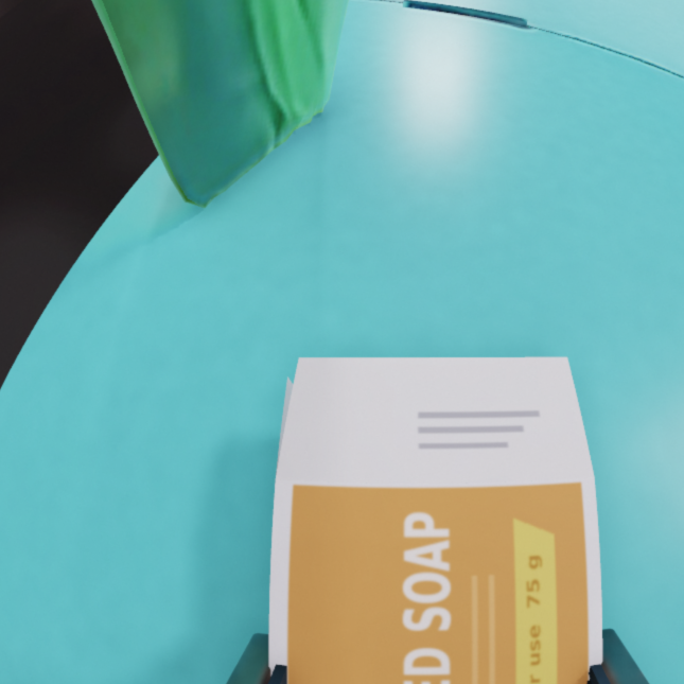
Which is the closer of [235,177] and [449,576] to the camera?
[449,576]

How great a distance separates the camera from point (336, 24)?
147mm

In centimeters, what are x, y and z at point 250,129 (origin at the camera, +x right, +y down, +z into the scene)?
(-3.5, -7.7, 16.0)

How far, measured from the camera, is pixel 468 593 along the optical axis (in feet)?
0.226

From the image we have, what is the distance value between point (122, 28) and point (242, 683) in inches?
5.16

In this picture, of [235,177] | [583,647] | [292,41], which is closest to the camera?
[583,647]

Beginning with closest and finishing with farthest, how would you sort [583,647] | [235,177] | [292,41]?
[583,647]
[292,41]
[235,177]

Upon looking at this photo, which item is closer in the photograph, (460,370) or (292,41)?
(460,370)

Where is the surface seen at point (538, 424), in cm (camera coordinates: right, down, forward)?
(3.6, 1.6, 8.1)

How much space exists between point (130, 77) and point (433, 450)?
112mm

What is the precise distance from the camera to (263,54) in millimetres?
131

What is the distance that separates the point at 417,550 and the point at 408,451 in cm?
1.8

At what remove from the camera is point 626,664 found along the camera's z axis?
0.056 meters

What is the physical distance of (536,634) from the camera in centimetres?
6.3

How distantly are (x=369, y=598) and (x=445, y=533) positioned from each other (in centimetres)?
1.7

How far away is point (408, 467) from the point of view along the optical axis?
81 millimetres

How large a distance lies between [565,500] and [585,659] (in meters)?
0.030

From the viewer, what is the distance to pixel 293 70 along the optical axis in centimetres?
15.1

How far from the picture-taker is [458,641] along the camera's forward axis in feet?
0.215

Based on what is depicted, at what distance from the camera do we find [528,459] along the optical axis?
0.078 m

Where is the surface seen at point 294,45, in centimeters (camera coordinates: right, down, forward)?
(-2.0, -10.0, 13.9)

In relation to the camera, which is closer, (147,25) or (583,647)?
(583,647)
